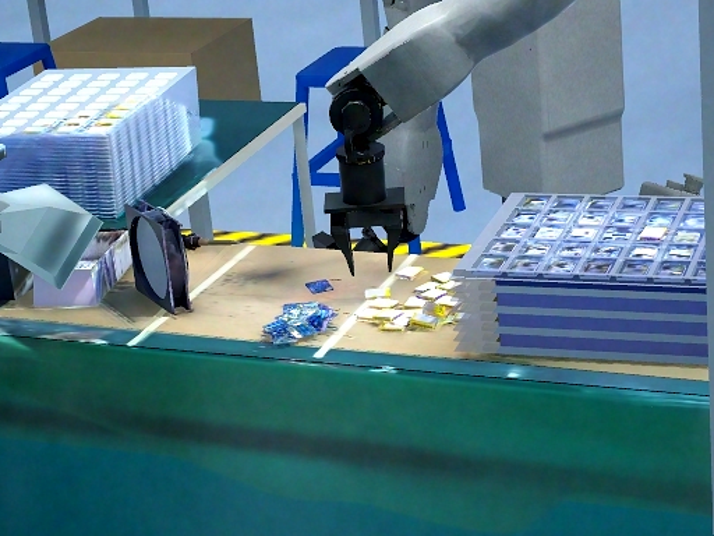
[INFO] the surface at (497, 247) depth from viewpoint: 2.20m
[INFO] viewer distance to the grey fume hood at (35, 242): 2.30m
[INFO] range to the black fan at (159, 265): 2.41m
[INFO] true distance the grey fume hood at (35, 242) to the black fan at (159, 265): 0.18m
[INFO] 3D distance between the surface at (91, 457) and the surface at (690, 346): 0.69m
